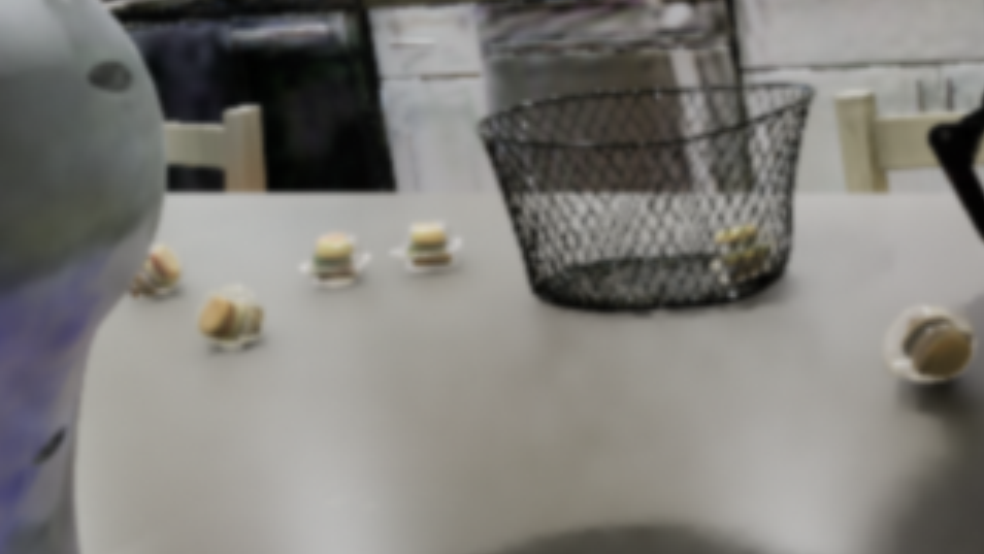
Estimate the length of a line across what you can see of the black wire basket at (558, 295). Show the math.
Physical size: about 16.6 cm
Edge pixels: (507, 207), (795, 191)
Size in the image = sqrt((795 - 507)^2 + (207 - 191)^2) = 288 px
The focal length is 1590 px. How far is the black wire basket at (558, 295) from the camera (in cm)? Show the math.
Depth = focal length * physical size / size in the image = 1590 * 16.6 / 288 = 91.6 cm
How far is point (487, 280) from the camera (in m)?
1.017
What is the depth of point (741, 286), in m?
0.926
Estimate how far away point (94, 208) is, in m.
0.342
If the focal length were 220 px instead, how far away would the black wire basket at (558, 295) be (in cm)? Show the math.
Depth = focal length * physical size / size in the image = 220 * 16.6 / 288 = 12.7 cm
